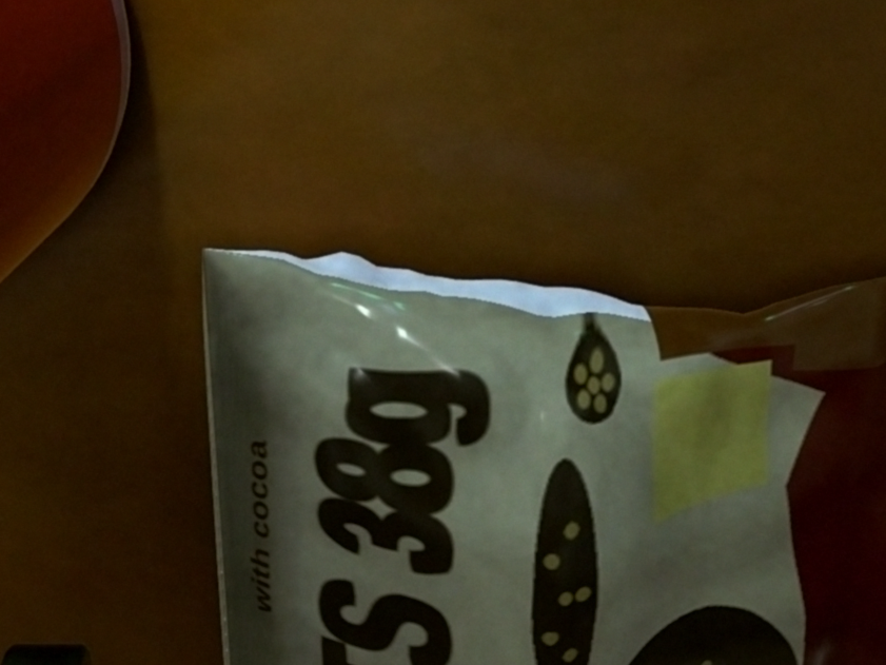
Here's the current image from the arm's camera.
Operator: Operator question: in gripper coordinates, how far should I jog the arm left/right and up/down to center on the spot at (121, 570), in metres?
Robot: 0.050 meters to the left and 0.019 meters down
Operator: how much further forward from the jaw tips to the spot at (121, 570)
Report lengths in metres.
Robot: 0.021 meters
